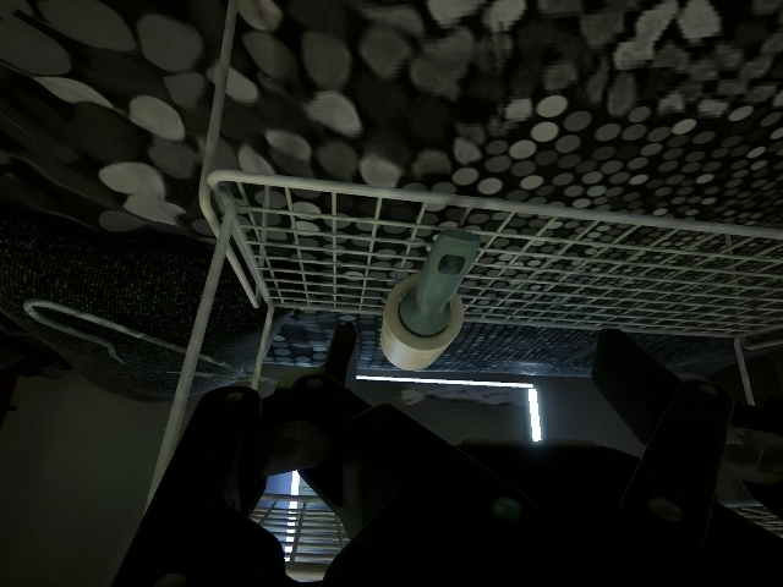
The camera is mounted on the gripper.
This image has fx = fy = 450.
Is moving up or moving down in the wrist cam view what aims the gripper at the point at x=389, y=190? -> up
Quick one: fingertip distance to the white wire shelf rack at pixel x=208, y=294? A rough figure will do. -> 14 centimetres
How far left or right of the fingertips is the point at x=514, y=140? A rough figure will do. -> right 9 centimetres
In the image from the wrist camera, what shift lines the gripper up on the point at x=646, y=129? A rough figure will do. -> right 20 centimetres, up 7 centimetres
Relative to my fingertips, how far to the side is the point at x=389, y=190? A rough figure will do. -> left 3 centimetres
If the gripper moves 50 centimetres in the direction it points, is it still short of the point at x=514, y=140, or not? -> no
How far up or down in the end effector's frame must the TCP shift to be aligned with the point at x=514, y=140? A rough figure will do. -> up 6 centimetres
